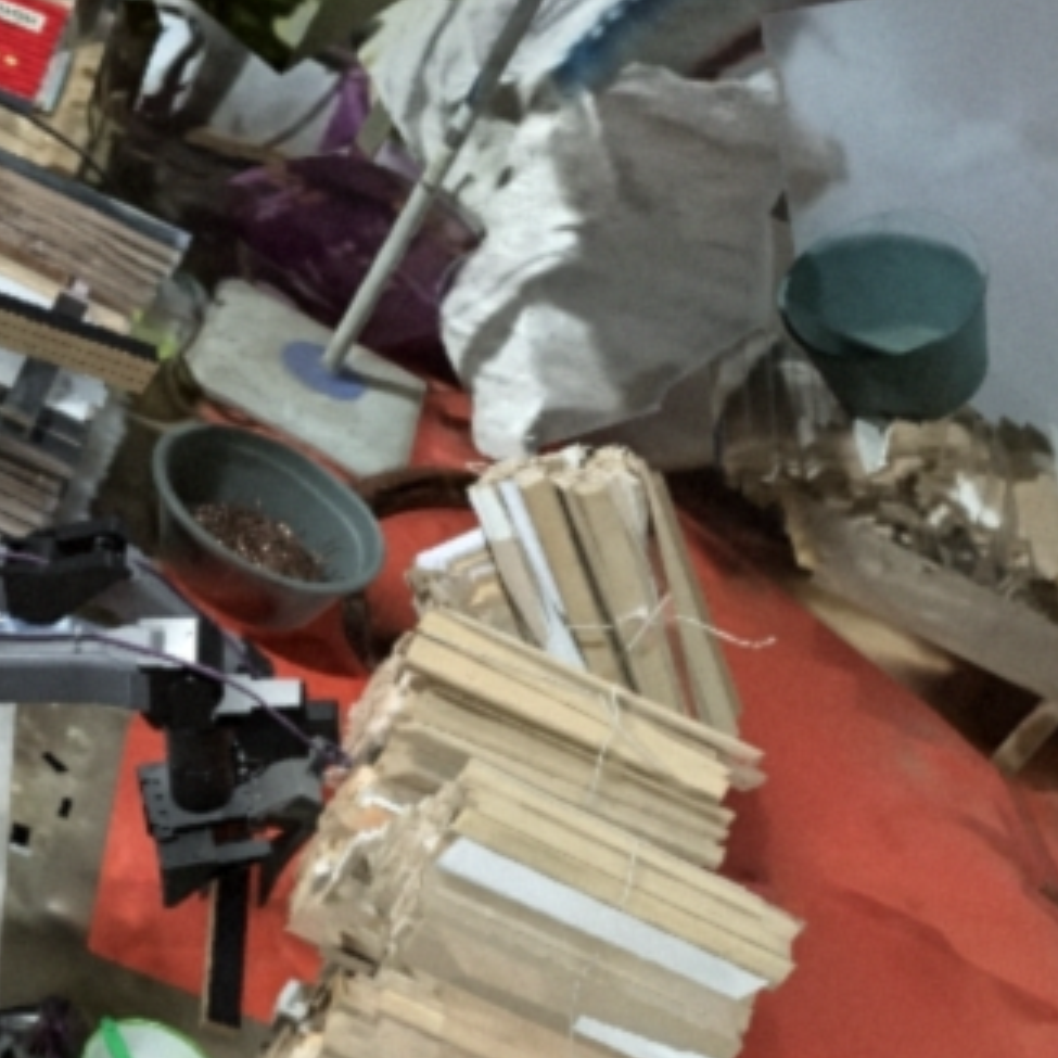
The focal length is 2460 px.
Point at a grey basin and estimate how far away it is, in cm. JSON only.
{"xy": [232, 457], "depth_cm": 326.8}
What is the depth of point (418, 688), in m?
2.79
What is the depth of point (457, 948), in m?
2.59
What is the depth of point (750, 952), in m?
2.74
